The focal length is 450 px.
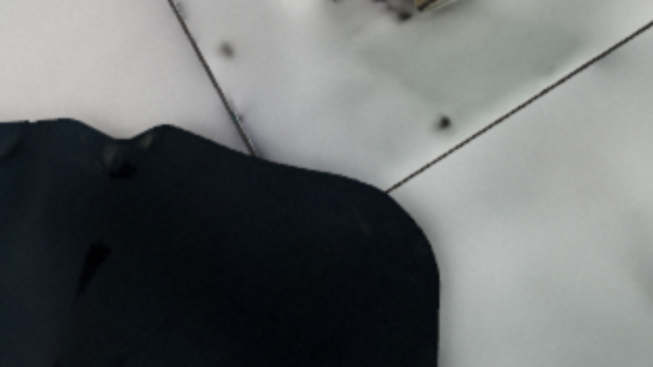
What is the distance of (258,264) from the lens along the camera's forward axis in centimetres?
16.4

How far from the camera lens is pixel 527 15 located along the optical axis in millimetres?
162

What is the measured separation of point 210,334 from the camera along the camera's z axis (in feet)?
0.562

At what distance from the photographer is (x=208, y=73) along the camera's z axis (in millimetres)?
202

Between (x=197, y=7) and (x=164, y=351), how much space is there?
0.155 meters

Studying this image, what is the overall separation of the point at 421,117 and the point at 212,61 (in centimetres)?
10.0

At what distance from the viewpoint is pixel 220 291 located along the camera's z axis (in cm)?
16.9

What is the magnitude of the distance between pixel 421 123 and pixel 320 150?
0.134 ft

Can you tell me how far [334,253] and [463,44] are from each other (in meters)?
0.092

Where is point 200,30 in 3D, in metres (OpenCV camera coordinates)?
(-0.061, -0.074, 0.207)

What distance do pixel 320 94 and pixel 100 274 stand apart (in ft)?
0.392

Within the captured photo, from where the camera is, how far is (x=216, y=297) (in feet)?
0.557

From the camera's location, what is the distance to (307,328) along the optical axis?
157 mm

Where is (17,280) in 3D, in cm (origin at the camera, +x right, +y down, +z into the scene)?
(-14.4, 4.5, 20.7)

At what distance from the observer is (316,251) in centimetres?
16.4

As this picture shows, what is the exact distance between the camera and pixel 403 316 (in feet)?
0.497

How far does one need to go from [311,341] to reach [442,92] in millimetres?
101

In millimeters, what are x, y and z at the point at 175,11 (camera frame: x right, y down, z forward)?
(-76, -87, 215)
